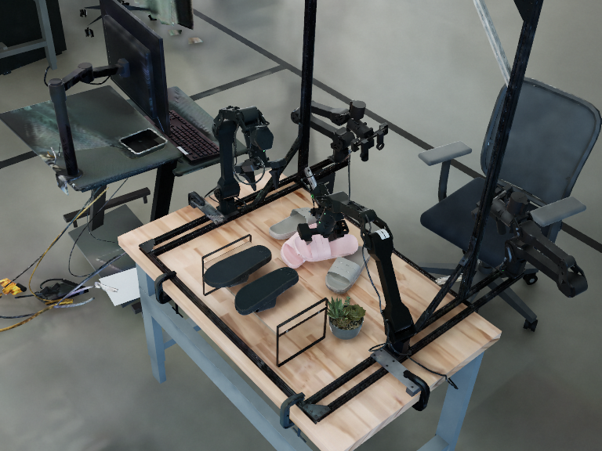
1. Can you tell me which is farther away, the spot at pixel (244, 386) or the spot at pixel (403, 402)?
spot at pixel (244, 386)
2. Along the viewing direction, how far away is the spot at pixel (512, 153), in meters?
3.41
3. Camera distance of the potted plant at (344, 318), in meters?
2.33
